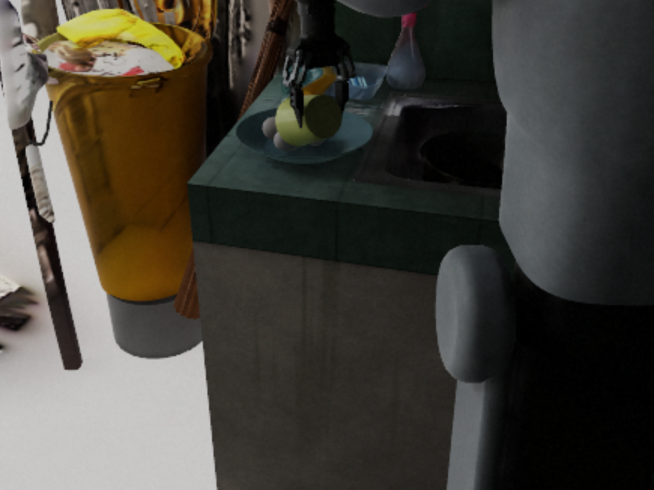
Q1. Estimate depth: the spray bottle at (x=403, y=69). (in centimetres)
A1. 137.6

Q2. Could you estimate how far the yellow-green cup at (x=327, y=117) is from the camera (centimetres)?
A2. 99.1

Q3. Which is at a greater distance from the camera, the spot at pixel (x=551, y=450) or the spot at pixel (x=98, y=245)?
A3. spot at pixel (x=98, y=245)

